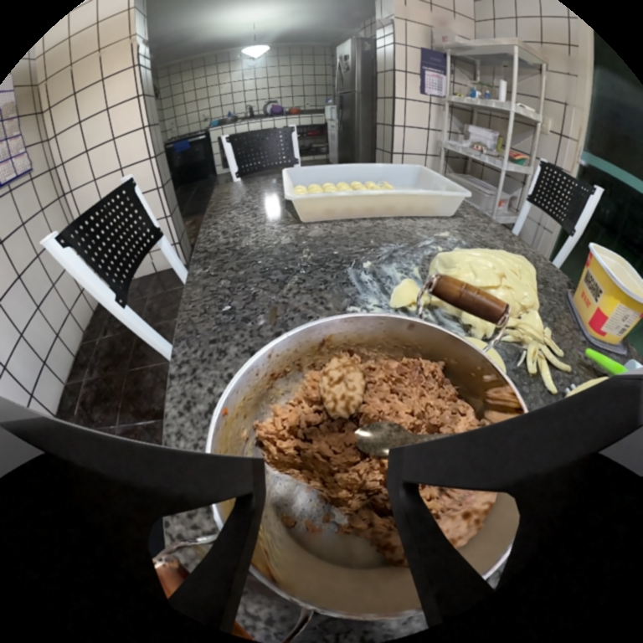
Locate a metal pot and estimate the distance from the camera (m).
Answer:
(501, 396), 0.151 m

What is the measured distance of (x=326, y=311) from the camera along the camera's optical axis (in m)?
0.323

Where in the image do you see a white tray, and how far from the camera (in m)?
(405, 197), 0.482 m

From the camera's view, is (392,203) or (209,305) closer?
(209,305)

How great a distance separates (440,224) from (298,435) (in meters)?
0.501

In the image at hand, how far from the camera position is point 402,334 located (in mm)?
199

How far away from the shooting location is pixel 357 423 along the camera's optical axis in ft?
0.553

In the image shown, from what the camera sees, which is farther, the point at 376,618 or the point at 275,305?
the point at 275,305

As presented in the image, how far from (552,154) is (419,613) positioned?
6.577 ft

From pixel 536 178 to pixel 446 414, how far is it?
3.614 feet

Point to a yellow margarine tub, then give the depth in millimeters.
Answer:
[609,284], 219 millimeters

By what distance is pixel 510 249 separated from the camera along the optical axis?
0.433 metres

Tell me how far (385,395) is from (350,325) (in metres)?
0.057

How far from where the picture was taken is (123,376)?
1.099m

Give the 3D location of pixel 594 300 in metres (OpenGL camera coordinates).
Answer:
(0.389, 0.030, -0.253)

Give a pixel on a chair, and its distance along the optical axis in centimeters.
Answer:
(518,225), 85.5 centimeters

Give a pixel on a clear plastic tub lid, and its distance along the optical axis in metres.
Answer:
(598, 343), 0.250 metres

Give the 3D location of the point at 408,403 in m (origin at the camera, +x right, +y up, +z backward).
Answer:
(0.060, -0.056, -0.177)

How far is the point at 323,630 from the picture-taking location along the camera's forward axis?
0.098 meters

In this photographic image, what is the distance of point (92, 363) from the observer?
115.3 cm

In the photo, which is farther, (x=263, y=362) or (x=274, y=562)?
(x=263, y=362)

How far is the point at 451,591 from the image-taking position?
3.2 cm
